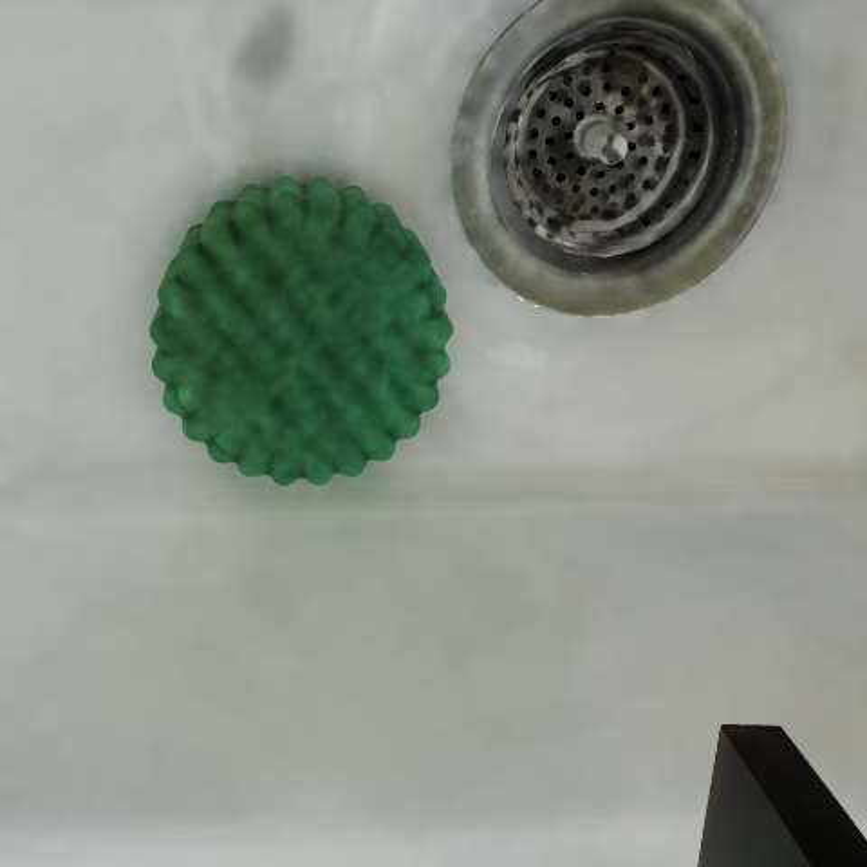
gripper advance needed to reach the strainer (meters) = 0.264
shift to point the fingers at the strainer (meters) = right: 0.093, then up: 0.065
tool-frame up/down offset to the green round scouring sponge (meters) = up: 0.013
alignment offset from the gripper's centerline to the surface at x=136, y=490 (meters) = left: 0.073, then down: 0.065
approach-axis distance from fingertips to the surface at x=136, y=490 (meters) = 0.228
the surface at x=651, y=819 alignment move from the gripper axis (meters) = right: 0.078, then down: 0.093
